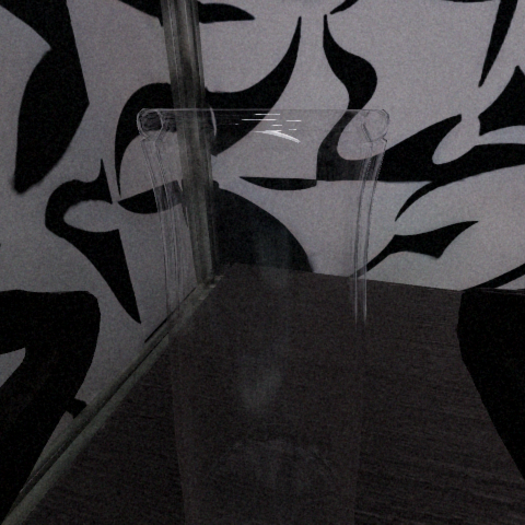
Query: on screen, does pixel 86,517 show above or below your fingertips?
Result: Pixel 86,517 appears below the fingertips in the shot.
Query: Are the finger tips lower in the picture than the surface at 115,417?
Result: No.
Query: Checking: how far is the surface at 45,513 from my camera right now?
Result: Maybe 17.1 cm.
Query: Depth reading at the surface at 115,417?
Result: 22.4 cm from the camera.
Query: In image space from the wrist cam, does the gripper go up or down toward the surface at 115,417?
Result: Camera frame says down.
